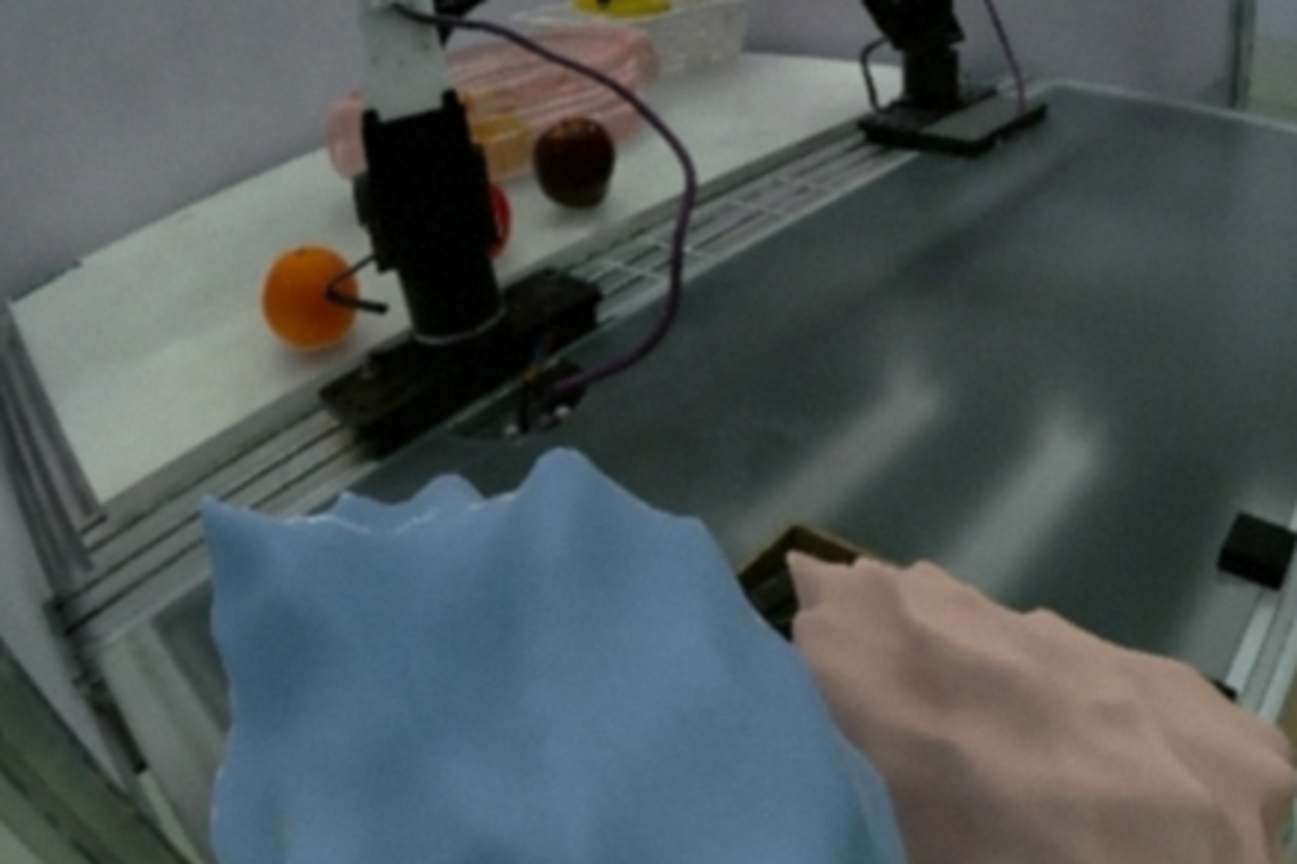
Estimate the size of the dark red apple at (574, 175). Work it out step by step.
True size ≈ 8.4 cm
Edges: (574, 119), (574, 210)
Size in pixels = 210 - 119 = 91 px
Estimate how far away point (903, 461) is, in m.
0.476
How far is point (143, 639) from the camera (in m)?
0.403
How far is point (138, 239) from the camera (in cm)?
99.7
